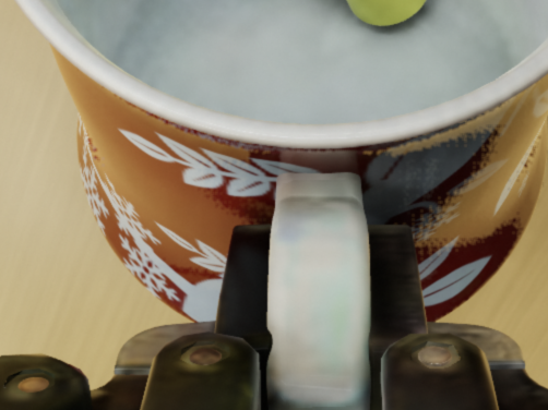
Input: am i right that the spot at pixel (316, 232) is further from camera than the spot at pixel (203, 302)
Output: No
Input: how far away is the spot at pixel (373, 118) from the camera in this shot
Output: Approx. 248mm
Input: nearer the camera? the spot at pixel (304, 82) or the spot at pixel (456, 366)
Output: The spot at pixel (456, 366)
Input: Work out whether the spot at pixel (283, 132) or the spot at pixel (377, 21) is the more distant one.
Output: The spot at pixel (377, 21)
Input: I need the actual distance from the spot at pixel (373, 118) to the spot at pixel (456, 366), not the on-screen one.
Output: Approx. 118mm
